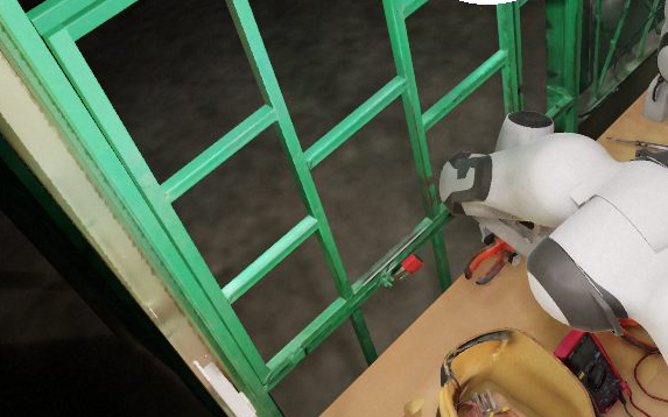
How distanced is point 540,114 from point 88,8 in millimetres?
706

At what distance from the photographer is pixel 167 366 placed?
2.413 meters

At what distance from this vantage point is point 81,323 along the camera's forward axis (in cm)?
261.5

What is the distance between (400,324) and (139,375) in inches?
34.57

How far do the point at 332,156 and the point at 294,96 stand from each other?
0.436m

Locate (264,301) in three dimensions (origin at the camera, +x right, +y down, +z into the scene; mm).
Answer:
(-238, 316, 2491)

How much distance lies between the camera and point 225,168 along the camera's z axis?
295.8 cm

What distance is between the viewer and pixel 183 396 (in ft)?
7.627

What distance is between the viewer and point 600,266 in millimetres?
684

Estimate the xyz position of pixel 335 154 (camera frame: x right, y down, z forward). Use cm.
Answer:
(0.5, -21.3, 286.5)

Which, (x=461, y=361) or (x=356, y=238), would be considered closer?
(x=461, y=361)

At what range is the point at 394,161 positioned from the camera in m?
2.768

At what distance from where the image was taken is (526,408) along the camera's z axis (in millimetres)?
1166

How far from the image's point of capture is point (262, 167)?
291.3 cm

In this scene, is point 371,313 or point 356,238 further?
point 356,238

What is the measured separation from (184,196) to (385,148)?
816 millimetres

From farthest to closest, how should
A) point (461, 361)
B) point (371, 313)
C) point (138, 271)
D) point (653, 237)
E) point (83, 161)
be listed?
point (371, 313) → point (461, 361) → point (138, 271) → point (83, 161) → point (653, 237)
